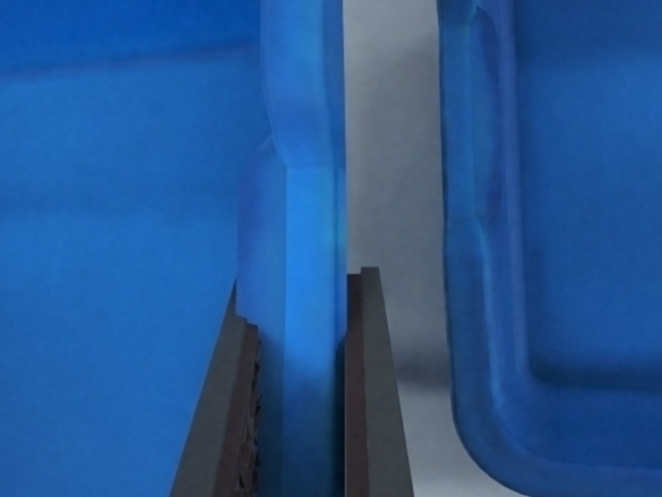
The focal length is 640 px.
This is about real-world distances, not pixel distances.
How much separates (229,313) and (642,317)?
0.666 feet

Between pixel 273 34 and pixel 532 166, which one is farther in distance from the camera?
pixel 532 166

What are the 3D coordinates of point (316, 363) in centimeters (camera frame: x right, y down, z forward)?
(-0.2, 1.9, 10.5)

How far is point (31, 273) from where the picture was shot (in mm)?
202

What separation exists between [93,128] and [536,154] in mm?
177

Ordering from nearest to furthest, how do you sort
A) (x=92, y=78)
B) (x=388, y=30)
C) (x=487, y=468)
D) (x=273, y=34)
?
1. (x=273, y=34)
2. (x=487, y=468)
3. (x=92, y=78)
4. (x=388, y=30)

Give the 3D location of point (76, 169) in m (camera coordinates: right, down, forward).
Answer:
(-0.080, -0.025, 0.204)

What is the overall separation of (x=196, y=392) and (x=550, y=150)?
0.179 metres

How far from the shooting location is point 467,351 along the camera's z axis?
0.632 feet

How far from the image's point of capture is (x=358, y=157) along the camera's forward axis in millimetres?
292

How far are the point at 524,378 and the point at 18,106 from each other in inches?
7.91

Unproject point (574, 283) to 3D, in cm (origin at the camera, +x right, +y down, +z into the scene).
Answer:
(10.0, 1.4, 26.2)

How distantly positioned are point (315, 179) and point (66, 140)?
5.06 inches

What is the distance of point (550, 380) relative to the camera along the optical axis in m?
0.258

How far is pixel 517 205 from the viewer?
261 millimetres

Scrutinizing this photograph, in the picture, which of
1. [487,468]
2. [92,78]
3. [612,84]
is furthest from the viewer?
[612,84]

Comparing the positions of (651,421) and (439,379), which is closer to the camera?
(651,421)

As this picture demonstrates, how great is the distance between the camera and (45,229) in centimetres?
20.3

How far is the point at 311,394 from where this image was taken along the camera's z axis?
10.5 centimetres

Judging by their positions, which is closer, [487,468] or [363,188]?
[487,468]

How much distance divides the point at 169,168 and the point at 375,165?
117 millimetres

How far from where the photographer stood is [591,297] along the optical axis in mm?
260

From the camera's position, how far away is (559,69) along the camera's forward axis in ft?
0.901
